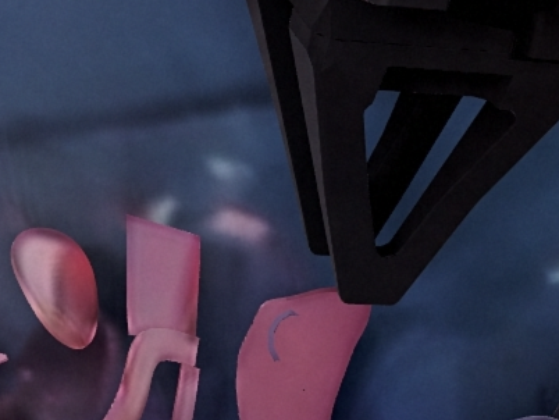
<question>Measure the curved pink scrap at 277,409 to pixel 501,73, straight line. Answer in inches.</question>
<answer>4.7 inches.</answer>
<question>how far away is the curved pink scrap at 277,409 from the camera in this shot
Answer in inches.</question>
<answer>21.6 inches.</answer>
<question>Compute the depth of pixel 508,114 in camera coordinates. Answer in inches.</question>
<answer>19.4 inches.</answer>
